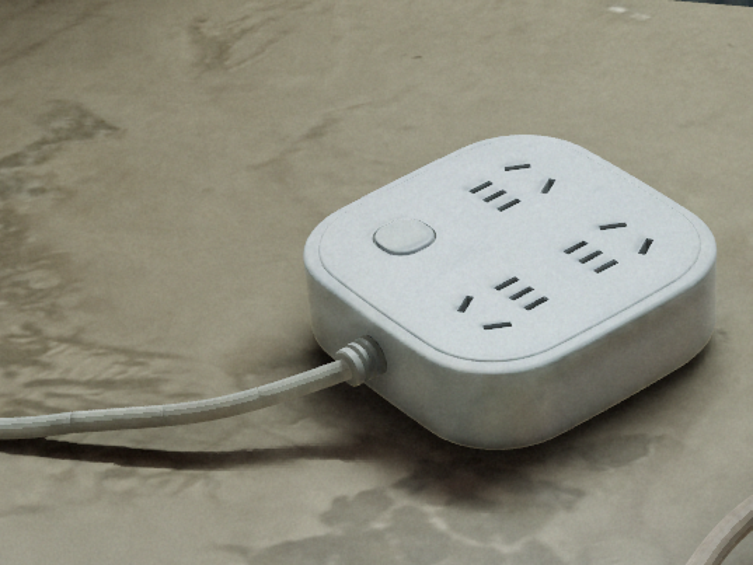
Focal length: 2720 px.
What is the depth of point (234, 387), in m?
0.776
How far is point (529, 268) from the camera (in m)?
0.753
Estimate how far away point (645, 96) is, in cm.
87.1
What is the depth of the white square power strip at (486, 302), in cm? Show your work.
Actual size ≈ 10.8 cm
Opposite edges: (352, 372), (678, 203)
Size in the image = √((678 − 352)² + (372 − 203)²) = 367 px
Distance = focal length × actual size / size in the image = 2720 × 10.8 / 367 = 80.0 cm
